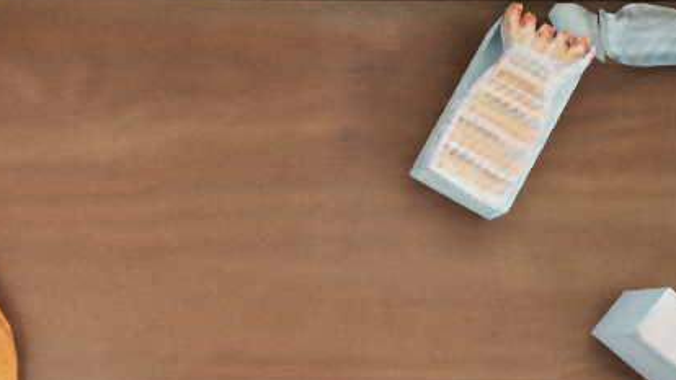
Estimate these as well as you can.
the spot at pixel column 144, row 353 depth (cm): 31.2
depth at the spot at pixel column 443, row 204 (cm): 33.5
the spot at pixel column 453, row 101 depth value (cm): 32.4
